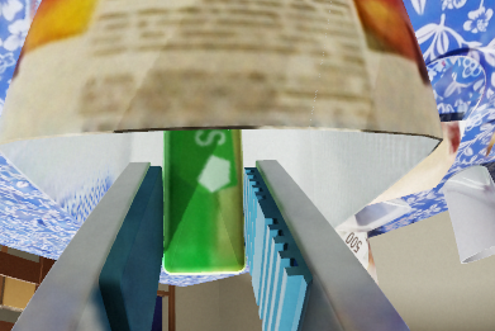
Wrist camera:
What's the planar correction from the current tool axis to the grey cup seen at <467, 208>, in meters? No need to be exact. right: 0.27 / down: 0.08
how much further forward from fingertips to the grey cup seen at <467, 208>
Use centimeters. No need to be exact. 13
